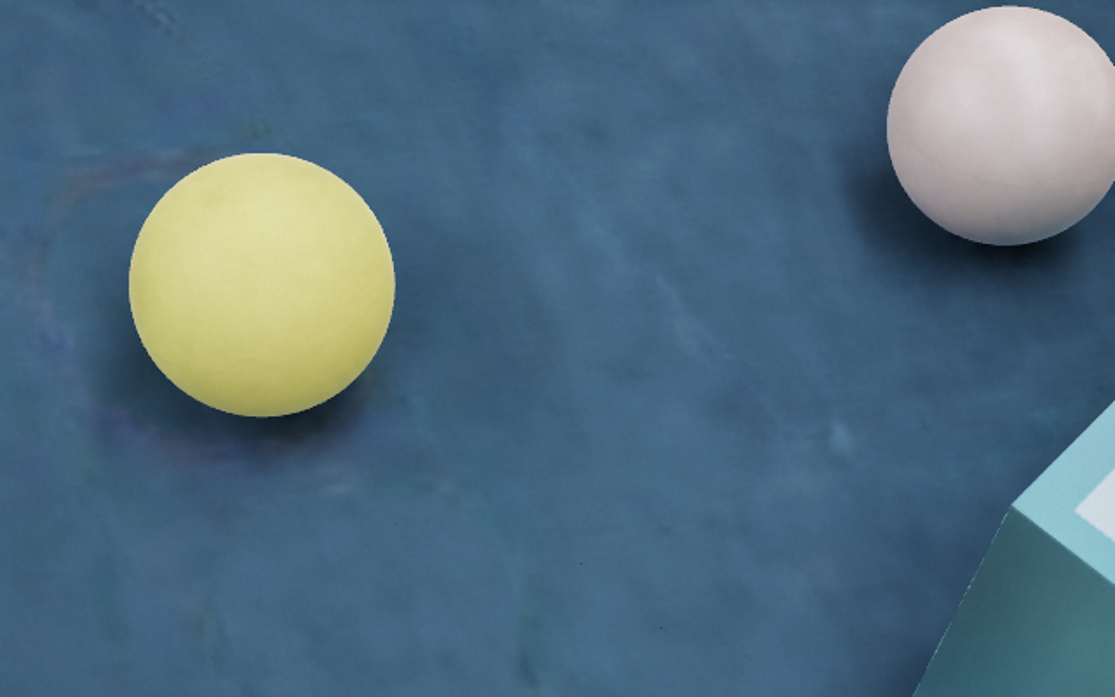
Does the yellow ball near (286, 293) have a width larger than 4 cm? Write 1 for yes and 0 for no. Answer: 1
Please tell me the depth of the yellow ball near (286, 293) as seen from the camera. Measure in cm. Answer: ~55.3 cm
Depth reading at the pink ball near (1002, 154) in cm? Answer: ~62.4 cm
